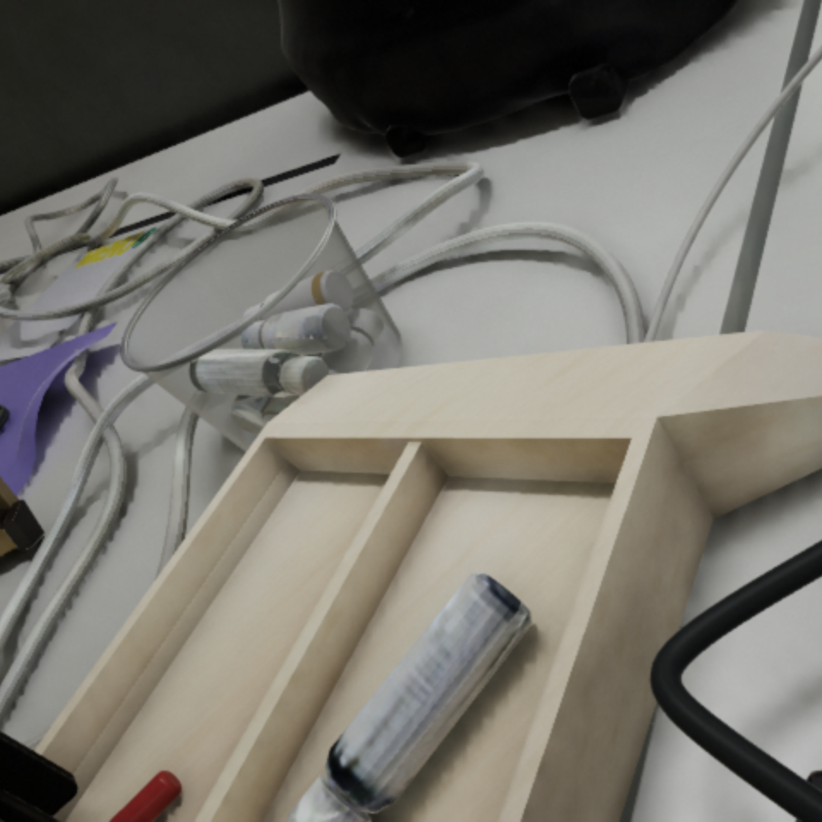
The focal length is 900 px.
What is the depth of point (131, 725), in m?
0.32
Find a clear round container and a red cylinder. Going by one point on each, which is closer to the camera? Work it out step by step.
Clear round container: at (278, 240), depth ≈ 45.0 cm
Red cylinder: at (158, 800), depth ≈ 27.3 cm
Depths: 27.3 < 45.0
Closer to the camera: red cylinder
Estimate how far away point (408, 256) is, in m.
0.50
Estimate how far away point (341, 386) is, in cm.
36.6
